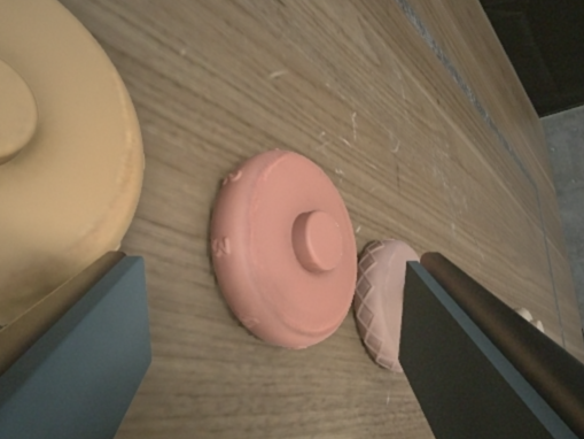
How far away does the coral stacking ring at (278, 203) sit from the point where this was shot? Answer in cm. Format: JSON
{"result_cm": 16.5}
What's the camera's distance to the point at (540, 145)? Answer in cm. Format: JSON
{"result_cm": 91.1}
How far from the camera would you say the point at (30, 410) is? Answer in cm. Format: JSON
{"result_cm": 4.0}
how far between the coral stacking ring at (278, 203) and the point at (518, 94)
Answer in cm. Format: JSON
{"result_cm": 80.9}
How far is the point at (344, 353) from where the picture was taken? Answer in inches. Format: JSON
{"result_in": 8.3}
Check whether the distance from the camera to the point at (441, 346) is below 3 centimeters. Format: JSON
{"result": false}
